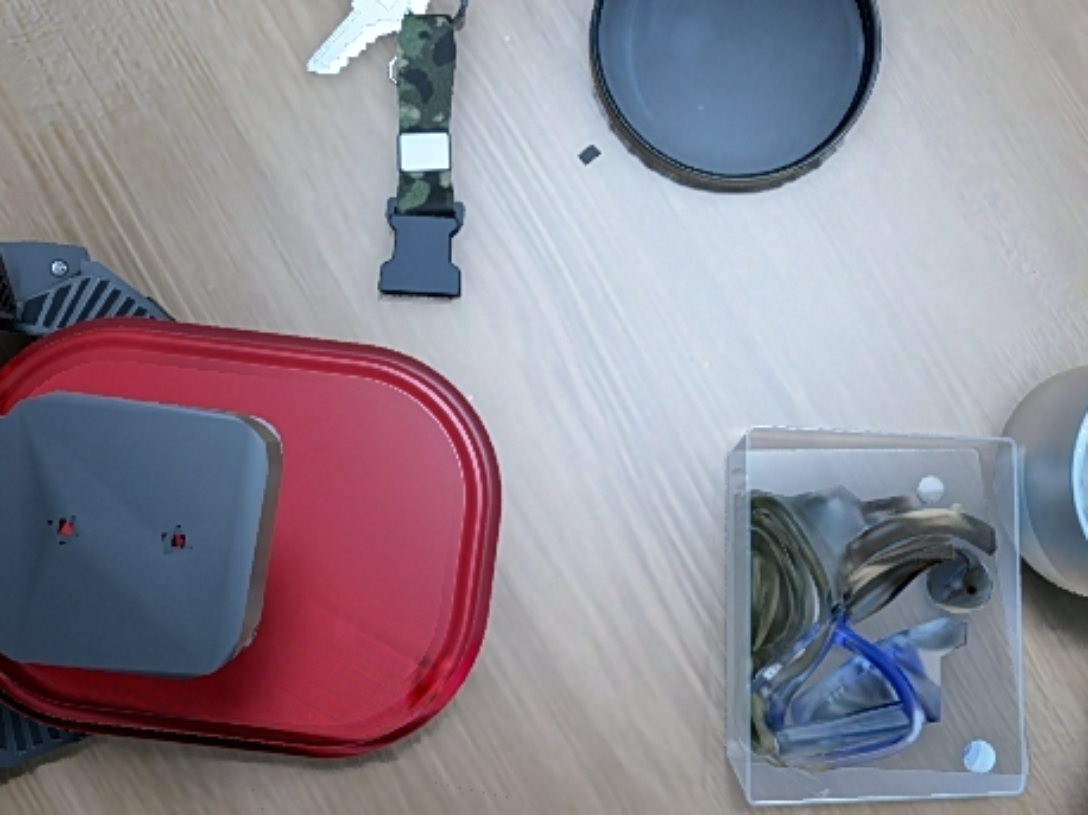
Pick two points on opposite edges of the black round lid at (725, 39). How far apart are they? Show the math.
Actual size ≈ 10.0 cm
Edge pixels: (589, 39), (881, 39)
Size in pixels = 881 − 589 = 292 px
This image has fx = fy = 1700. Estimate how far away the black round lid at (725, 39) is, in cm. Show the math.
Depth = focal length × actual size ÷ size in pixels = 1700 × 10.0 ÷ 292 = 58.2 cm
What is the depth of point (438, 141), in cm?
57.7
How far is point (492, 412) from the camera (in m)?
0.573
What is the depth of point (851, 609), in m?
0.556
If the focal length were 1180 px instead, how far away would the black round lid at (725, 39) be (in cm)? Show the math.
Depth = focal length × actual size ÷ size in pixels = 1180 × 10.0 ÷ 292 = 40.4 cm
